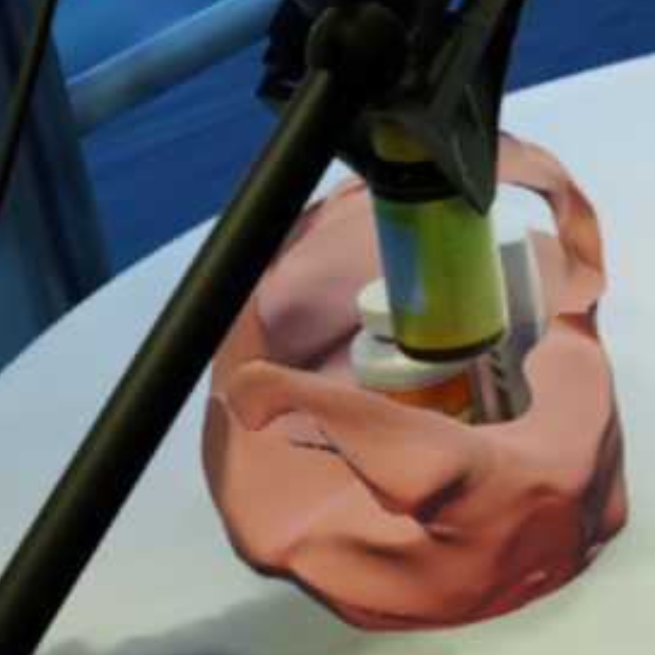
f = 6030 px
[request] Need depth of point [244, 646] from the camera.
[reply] ~2.63 m
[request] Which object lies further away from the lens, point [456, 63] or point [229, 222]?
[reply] point [456, 63]
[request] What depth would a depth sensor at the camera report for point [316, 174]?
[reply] ~1.94 m
